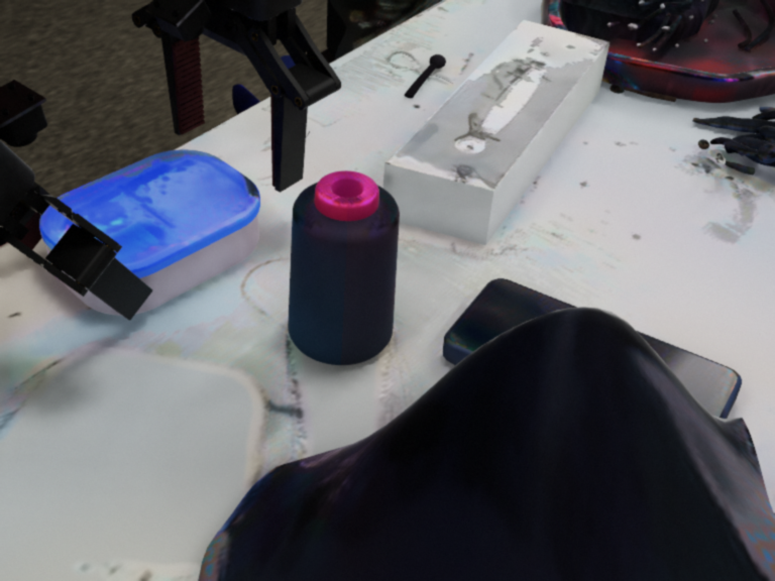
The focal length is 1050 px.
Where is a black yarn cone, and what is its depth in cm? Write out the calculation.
Location: (350, 219)
Opposite edges: (339, 364), (347, 170)
Apparent size = sqrt((347 - 339)**2 + (364 - 170)**2) = 194 px
Physical size ~ 11.6 cm
Depth = focal length * physical size / apparent size = 1050 * 11.6 / 194 = 62.8 cm
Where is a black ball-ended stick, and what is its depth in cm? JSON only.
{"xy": [434, 60], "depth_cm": 89.8}
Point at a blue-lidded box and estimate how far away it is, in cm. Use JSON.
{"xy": [224, 257], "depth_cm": 67.4}
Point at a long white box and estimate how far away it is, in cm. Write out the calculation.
Location: (522, 124)
Opposite edges: (452, 93), (546, 162)
Apparent size = sqrt((546 - 452)**2 + (162 - 93)**2) = 117 px
Physical size ~ 8.9 cm
Depth = focal length * physical size / apparent size = 1050 * 8.9 / 117 = 79.9 cm
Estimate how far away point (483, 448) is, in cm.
47.8
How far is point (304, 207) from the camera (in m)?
0.582
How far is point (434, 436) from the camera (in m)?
0.499
